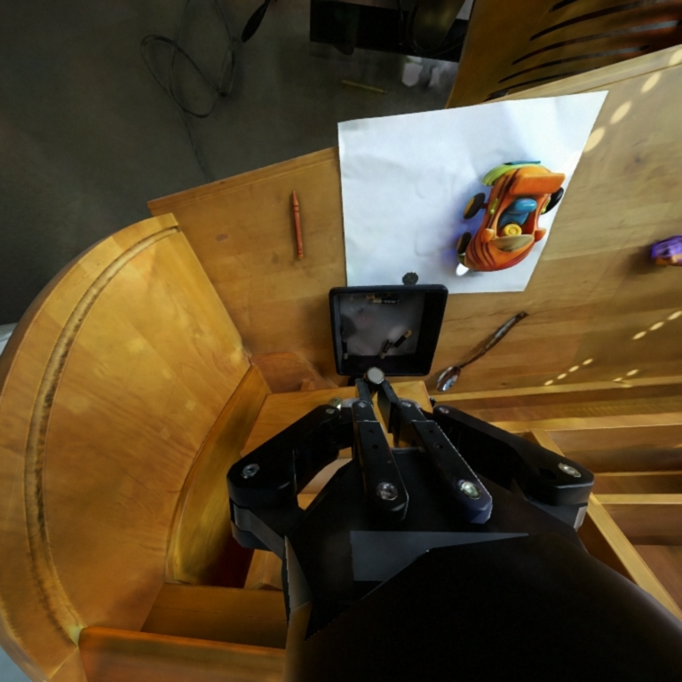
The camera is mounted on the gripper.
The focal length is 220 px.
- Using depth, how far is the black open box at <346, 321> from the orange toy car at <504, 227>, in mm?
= 251
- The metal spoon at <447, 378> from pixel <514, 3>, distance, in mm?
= 497
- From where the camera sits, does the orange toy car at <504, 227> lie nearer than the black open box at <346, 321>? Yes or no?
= Yes
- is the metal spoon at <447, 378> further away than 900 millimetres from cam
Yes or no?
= No
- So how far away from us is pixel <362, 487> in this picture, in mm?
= 72
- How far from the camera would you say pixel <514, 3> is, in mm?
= 236
